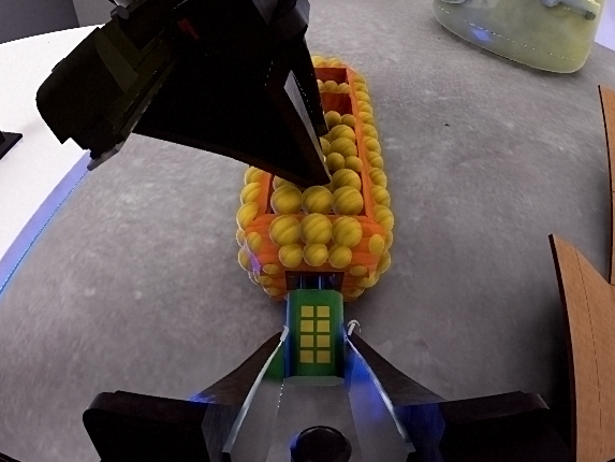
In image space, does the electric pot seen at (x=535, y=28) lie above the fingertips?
yes
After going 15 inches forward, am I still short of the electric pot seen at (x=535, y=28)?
no
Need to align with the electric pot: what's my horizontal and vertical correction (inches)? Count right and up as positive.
(10.3, 8.7)
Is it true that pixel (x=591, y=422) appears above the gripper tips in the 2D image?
no
